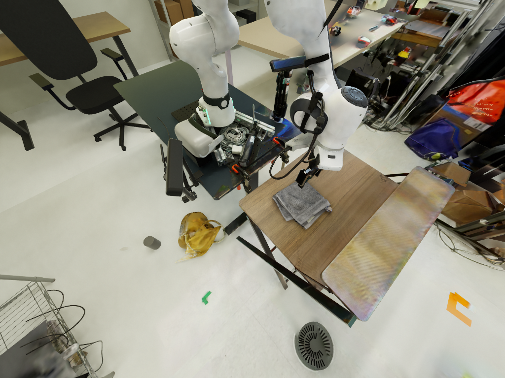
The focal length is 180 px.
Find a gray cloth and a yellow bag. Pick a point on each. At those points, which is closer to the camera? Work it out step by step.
Gray cloth: at (308, 212), depth ≈ 71.6 cm
Yellow bag: at (197, 227), depth ≈ 130.8 cm
Compare the depths: 71.6 < 130.8
Closer: gray cloth
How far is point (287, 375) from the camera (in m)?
0.990
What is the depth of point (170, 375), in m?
0.992
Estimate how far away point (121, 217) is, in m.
1.485
